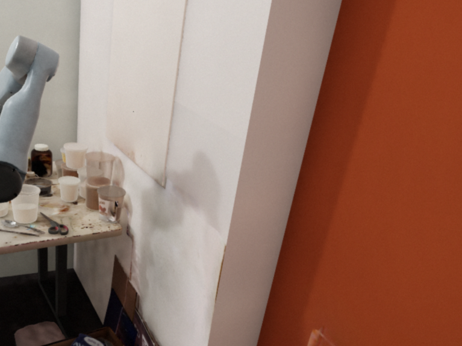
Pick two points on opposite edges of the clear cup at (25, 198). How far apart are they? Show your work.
Actual size ~ 16.0 cm
Edges: (22, 223), (27, 184)
Size in the image = sqrt((27 - 22)**2 + (223 - 184)**2) = 39 px
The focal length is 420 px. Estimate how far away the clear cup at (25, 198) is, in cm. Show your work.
Depth = focal length * actual size / size in the image = 420 * 16.0 / 39 = 172.3 cm
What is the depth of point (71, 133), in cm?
235.0
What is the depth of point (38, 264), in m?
2.46
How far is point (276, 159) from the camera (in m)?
1.20
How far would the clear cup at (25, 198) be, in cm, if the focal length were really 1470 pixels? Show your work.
Depth = focal length * actual size / size in the image = 1470 * 16.0 / 39 = 603.1 cm
